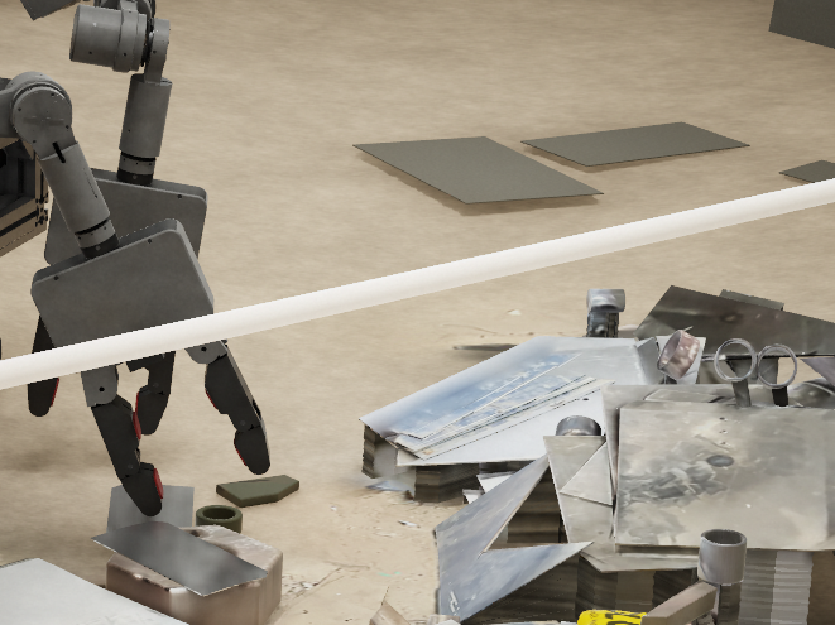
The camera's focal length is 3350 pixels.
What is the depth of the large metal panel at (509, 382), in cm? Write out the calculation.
Actual size ≈ 41.9 cm
Edges: (363, 415), (706, 340)
Apparent size = √((706 − 363)² + (415 − 340)²) = 351 px
Depth = focal length × actual size / apparent size = 3350 × 41.9 / 351 = 399.9 cm
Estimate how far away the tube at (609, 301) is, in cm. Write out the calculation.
Actual size ≈ 4.8 cm
Edges: (586, 301), (624, 301)
Apparent size = 624 − 586 = 38 px
Depth = focal length × actual size / apparent size = 3350 × 4.8 / 38 = 423.2 cm
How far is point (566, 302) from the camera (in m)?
4.72
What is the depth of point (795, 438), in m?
3.76
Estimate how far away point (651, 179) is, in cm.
536.1
